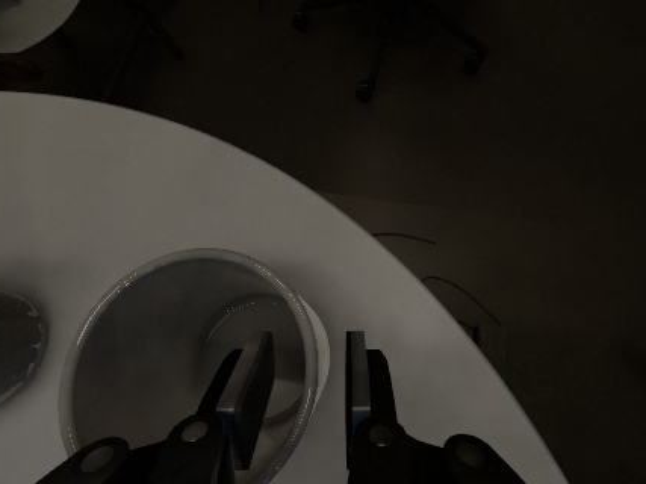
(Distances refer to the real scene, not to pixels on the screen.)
How far are the spot at pixel <145, 401> and the spot at pixel <52, 282> from each other?
About 13.6 cm

which of the spot at pixel <223, 37> and the spot at pixel <433, 276> does the camera see from farther away
The spot at pixel <223, 37>

From this vantage point, how far off is the spot at pixel <487, 475>?
About 6.1 cm

From the spot at pixel <239, 263>, how far is the spot at pixel <433, 276>?
About 89.9 cm

What's the z-distance of the spot at pixel <145, 401> from the camera?
About 13.9 cm

ok so the spot at pixel <519, 5> and the spot at pixel <52, 282>, which one is further away from the camera in this shot
The spot at pixel <519, 5>

Distance from the spot at pixel <223, 37> to the spot at pixel <519, 5>?
About 117.2 cm

